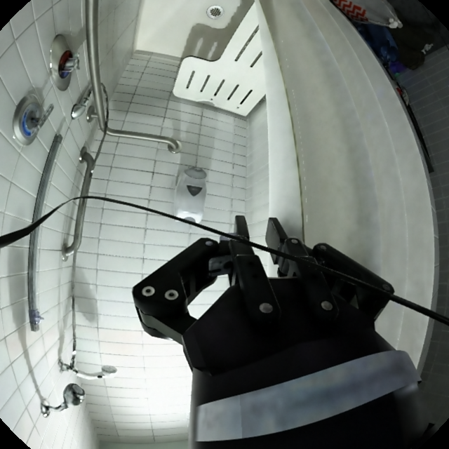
Q1. Tell me the horizontal and vertical moves to align the end effector with pixel 405,231. No need to be exact.
A1. Correction is 24 cm to the right and 3 cm down.

Q2. Tell me the horizontal and vertical moves to align the end effector with pixel 375,141. No need to be exact.
A2. Correction is 22 cm to the right and 9 cm up.

Q3. Tell me the horizontal and vertical moves to align the end effector with pixel 398,275. No need to be exact.
A3. Correction is 23 cm to the right and 8 cm down.

